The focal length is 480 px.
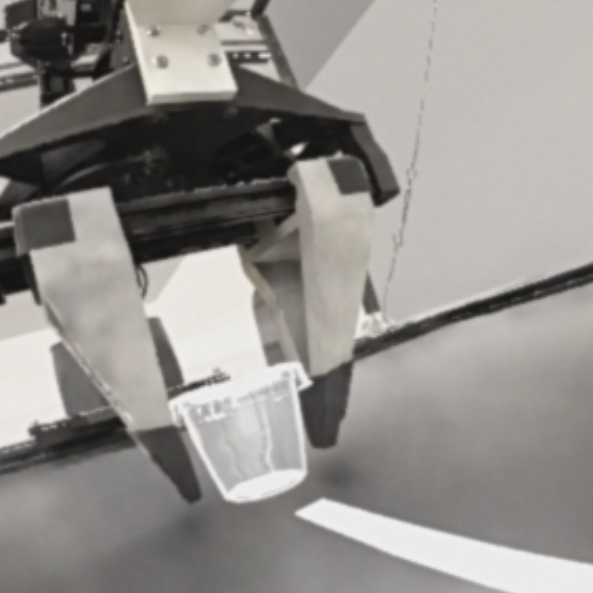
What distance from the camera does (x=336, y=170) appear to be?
14.7cm

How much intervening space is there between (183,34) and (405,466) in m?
0.138

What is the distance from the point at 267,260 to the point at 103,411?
0.810 ft

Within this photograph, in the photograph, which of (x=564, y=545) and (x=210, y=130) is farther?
(x=210, y=130)

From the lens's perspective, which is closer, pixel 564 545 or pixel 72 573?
pixel 564 545

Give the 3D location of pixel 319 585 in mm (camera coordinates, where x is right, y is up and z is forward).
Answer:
(5, -49, 70)

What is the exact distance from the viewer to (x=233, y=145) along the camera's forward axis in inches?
6.45

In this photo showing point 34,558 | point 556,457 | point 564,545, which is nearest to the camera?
point 564,545

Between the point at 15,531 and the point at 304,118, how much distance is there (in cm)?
19.0

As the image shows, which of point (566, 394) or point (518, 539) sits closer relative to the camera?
point (518, 539)

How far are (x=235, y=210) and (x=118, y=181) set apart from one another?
5.0 cm

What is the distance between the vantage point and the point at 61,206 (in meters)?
0.106

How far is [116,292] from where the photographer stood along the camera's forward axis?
0.111 meters

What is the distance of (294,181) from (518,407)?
100 mm

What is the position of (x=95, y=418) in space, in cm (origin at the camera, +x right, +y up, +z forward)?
(-16.0, -9.8, 34.9)

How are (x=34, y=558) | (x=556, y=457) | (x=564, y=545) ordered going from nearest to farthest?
(x=564, y=545), (x=556, y=457), (x=34, y=558)

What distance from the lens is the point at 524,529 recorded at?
0.217ft

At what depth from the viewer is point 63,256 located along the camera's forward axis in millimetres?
104

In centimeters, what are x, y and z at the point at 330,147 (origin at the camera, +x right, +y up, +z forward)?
(1.4, 6.0, 18.5)

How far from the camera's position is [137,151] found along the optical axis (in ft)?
0.444

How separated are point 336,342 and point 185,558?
79 mm

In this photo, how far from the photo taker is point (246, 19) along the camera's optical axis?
0.807 m

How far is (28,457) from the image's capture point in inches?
14.32
